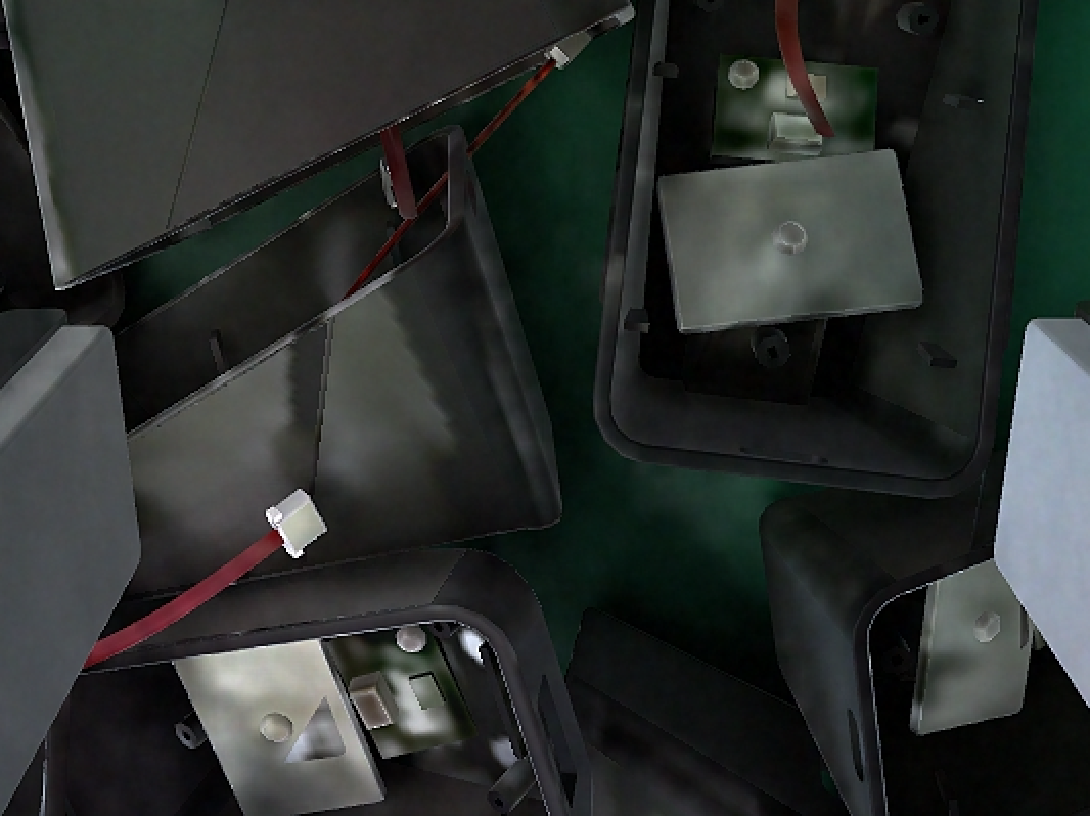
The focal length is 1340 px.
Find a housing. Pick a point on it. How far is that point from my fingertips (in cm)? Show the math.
Where the fingertips would meet: at (560, 443), depth ≈ 8.9 cm
Housing: at (767, 246), depth ≈ 15.3 cm
Ahead = object depth − fingertip depth = 15.3 − 8.9 = 6.4 cm
Right of the fingertips ≈ 2.8 cm
Down from the fingertips ≈ -2.1 cm
Distance = √(ahead² + right² + down²) = √(6.4² + 2.8² + (-2.1)²) = 7.3 cm
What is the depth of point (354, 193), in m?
0.17
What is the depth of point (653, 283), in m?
0.17
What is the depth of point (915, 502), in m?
0.17
